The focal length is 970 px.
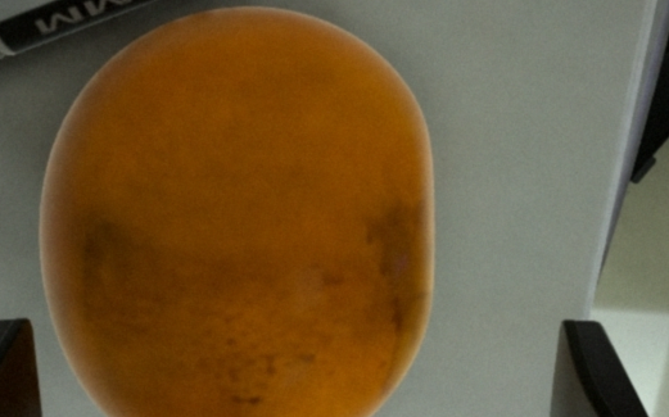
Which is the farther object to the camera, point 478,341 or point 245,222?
point 478,341

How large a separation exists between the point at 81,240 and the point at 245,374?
1.42 inches

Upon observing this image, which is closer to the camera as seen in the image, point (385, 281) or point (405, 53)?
point (385, 281)

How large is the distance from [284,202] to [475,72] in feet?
0.293

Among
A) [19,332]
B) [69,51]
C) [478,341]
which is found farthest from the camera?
[478,341]

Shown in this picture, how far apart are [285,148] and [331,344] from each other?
0.034 m

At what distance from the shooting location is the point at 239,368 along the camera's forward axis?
160mm

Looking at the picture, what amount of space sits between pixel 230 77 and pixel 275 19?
2.1 centimetres

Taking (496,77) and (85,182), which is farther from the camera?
(496,77)

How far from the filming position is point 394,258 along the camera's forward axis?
0.551 feet

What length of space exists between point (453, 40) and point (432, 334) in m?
0.077

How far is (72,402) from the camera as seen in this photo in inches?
10.11

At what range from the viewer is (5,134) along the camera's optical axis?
231 mm

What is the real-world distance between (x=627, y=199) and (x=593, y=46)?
978mm

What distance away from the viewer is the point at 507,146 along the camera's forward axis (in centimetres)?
23.7

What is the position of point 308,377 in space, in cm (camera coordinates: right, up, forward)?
(-0.4, -2.9, 16.4)

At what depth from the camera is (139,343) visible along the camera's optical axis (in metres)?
0.161

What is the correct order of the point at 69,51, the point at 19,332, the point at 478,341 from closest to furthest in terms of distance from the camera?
the point at 19,332
the point at 69,51
the point at 478,341

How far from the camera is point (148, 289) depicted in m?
0.158

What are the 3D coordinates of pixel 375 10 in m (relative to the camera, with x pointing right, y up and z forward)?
(0.009, 0.046, 0.224)

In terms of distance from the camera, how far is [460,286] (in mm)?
249

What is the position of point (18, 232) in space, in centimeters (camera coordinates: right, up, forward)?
(-7.9, -0.6, 24.0)

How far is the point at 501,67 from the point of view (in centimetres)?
23.0
